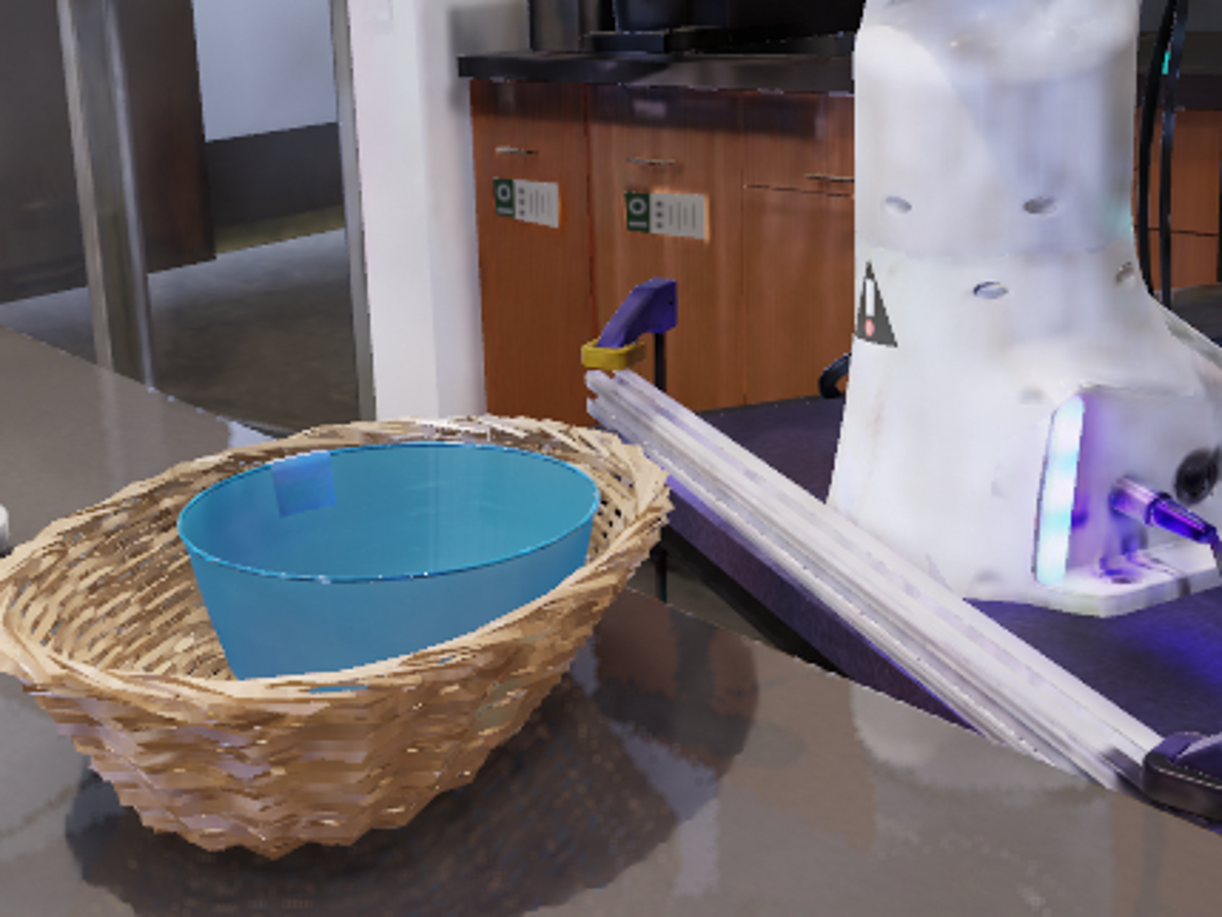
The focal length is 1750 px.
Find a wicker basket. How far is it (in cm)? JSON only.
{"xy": [206, 781], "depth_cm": 39.7}
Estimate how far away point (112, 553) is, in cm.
50.4
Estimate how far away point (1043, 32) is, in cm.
67.5
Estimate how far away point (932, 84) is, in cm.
68.6
